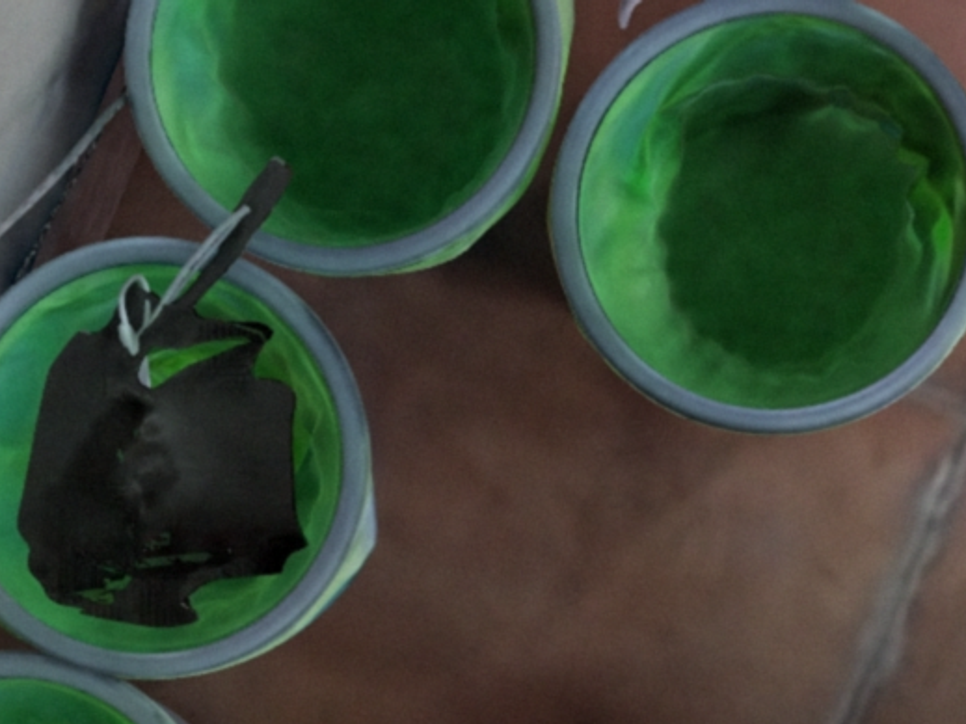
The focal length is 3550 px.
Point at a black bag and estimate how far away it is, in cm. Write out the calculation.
Location: (118, 464)
Edges: (42, 391), (294, 391)
Size in pixels = 294 - 42 = 252 px
True size ≈ 15.0 cm
Distance from the camera = focal length × true size / size in pixels = 3550 × 15.0 / 252 = 211.3 cm
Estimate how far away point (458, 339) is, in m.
2.401
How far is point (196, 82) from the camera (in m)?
2.191
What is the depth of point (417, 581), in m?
2.402
